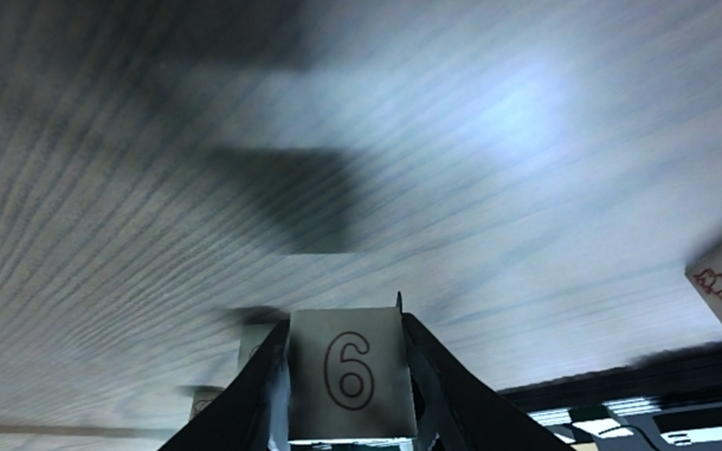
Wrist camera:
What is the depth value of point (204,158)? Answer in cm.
8.4 centimeters

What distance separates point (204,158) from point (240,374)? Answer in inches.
2.1 inches

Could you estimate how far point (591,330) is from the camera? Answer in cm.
19.0 centimeters

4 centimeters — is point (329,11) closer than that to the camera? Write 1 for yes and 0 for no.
0

